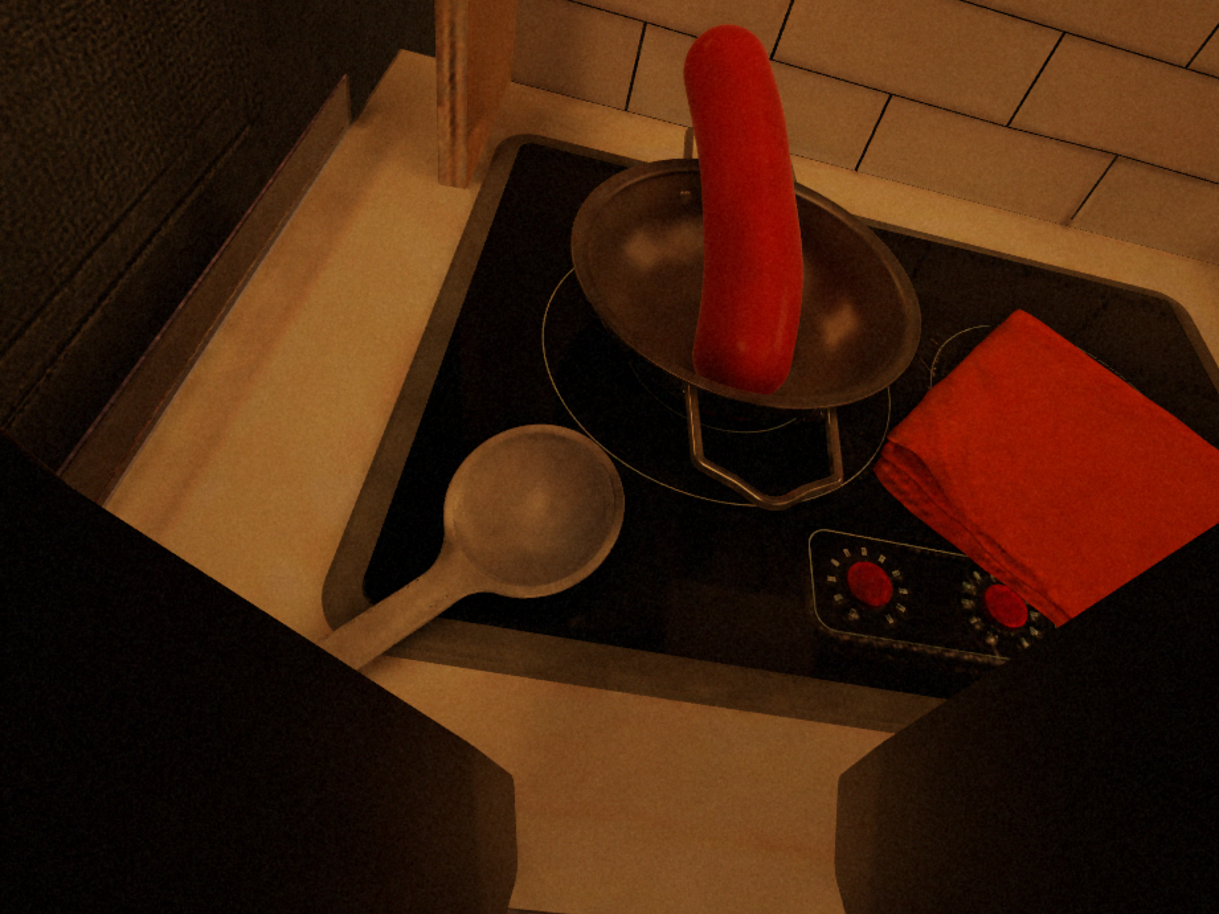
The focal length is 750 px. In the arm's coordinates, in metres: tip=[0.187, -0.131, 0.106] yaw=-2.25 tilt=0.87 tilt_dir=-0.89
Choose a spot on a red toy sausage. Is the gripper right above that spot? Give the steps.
Red toy sausage: pixel (763, 246)
Spot straight below the gripper: (581, 904)
Error right in the image: about 0.030 m
Error up in the image: about 0.143 m
Image right, in the arm's axes = (cos(yaw), sin(yaw)) = (cos(-2.25), sin(-2.25)) = (-0.628, -0.778)
Image up, in the arm's axes = (-sin(yaw), cos(yaw)) = (0.778, -0.628)
Move = error right * image right + error up * image up = 0.030 * (-0.628, -0.778) + 0.143 * (0.778, -0.628) = (0.092, -0.113) m
Target = tip + move = (0.187, -0.131) + (0.092, -0.113) = (0.279, -0.244) m
Length of the move = sqrt(0.092^2 + (-0.113)^2) = 0.146 m
Lined up (within 0.02 m)? 0.146 >= 0.02, so no
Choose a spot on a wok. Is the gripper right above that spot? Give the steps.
Wok: pixel (629, 259)
Spot straight below the gripper: (581, 904)
Error right in the image: about 0.000 m
Error up in the image: about 0.164 m
Image right, in the arm's axes = (cos(yaw), sin(yaw)) = (cos(-2.25), sin(-2.25)) = (-0.628, -0.778)
Image up, in the arm's axes = (-sin(yaw), cos(yaw)) = (0.778, -0.628)
Move = error right * image right + error up * image up = 0.000 * (-0.628, -0.778) + 0.164 * (0.778, -0.628) = (0.128, -0.103) m
Target = tip + move = (0.187, -0.131) + (0.128, -0.103) = (0.315, -0.234) m
Length of the move = sqrt(0.128^2 + (-0.103)^2) = 0.164 m
Lined up (within 0.02 m)? 0.164 >= 0.02, so no
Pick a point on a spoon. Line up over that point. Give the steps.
Spoon: pixel (514, 532)
Spot straight below the gripper: (581, 904)
Error right in the image: about -0.022 m
Error up in the image: about 0.070 m
Image right, in the arm's axes = (cos(yaw), sin(yaw)) = (cos(-2.25), sin(-2.25)) = (-0.628, -0.778)
Image up, in the arm's axes = (-sin(yaw), cos(yaw)) = (0.778, -0.628)
Move = error right * image right + error up * image up = -0.022 * (-0.628, -0.778) + 0.070 * (0.778, -0.628) = (0.068, -0.027) m
Target = tip + move = (0.187, -0.131) + (0.068, -0.027) = (0.255, -0.158) m
Length of the move = sqrt(0.068^2 + (-0.027)^2) = 0.073 m
Lined up before the move (within 0.02 m)? 0.073 >= 0.02, so no
